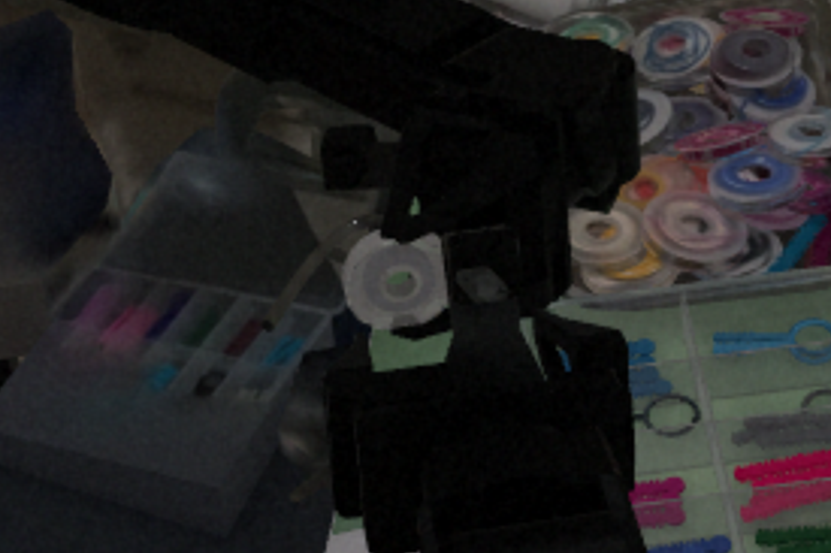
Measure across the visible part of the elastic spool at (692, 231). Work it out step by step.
Real size ≈ 5.9 cm
Edges: (644, 215), (745, 249)
Apparent size = √((745 - 644)² + (249 - 215)²) = 107 px
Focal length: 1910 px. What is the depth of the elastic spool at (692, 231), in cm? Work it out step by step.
Distance from the camera = focal length · real size / apparent size = 1910 · 5.9 / 107 = 105.3 cm
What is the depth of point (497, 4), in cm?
174.9
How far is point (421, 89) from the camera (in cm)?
99.3
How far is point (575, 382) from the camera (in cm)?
71.8
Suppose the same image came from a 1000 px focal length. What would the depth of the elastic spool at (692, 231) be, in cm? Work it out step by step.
Distance from the camera = focal length · real size / apparent size = 1000 · 5.9 / 107 = 55.1 cm
